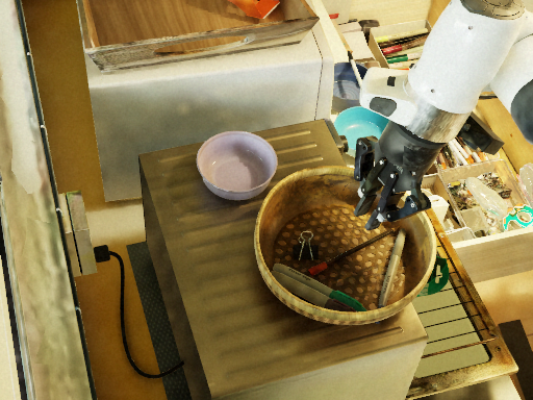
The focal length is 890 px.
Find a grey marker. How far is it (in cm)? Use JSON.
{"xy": [384, 293], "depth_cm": 118.3}
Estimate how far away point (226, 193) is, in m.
1.26
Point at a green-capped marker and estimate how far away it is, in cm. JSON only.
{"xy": [305, 279], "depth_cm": 118.4}
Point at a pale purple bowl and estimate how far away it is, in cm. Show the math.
Pixel: (232, 176)
Edges: (197, 165), (277, 165)
Size in the image = 277 - 197 = 80 px
Physical size ≈ 11.7 cm
Distance = focal length · physical size / size in the image = 890 · 11.7 / 80 = 130.2 cm
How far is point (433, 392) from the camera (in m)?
1.32
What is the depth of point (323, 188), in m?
1.29
